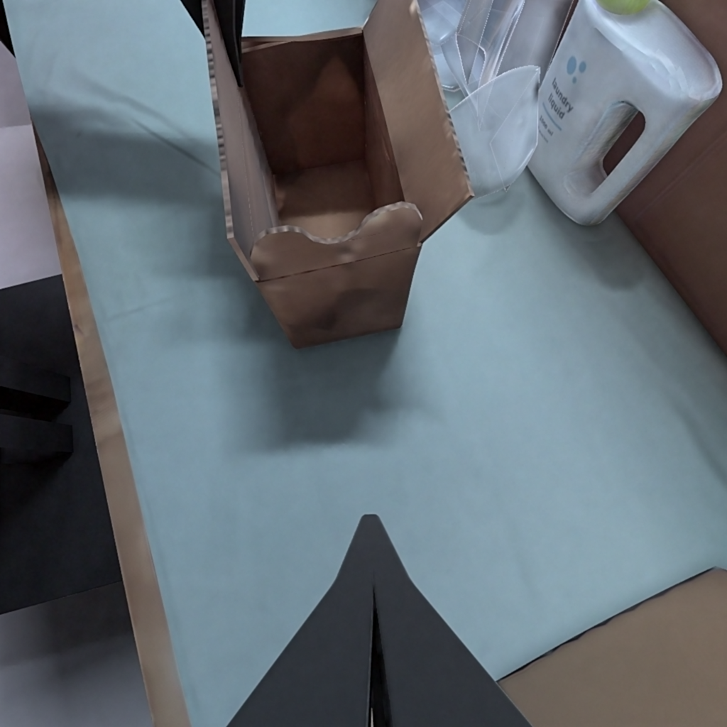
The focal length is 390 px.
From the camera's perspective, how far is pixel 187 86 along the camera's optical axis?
0.497m

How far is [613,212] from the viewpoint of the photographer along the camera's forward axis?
42.4 centimetres

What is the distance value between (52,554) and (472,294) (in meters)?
0.784

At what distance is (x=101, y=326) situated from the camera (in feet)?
1.338

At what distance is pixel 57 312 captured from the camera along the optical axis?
0.769 meters

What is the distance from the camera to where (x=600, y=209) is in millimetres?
393

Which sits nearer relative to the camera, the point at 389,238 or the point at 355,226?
the point at 389,238

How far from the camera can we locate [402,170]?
271 mm

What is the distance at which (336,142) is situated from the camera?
1.354 ft

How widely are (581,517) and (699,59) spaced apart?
1.206ft

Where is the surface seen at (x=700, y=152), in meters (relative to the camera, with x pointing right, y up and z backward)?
(0.284, 0.178, -0.325)

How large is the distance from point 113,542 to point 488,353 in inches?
26.71

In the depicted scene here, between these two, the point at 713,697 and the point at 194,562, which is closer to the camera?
the point at 713,697

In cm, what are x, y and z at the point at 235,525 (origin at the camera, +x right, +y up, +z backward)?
(-11.6, -14.7, -34.9)

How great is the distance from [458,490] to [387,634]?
1.015ft

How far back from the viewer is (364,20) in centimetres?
51.8
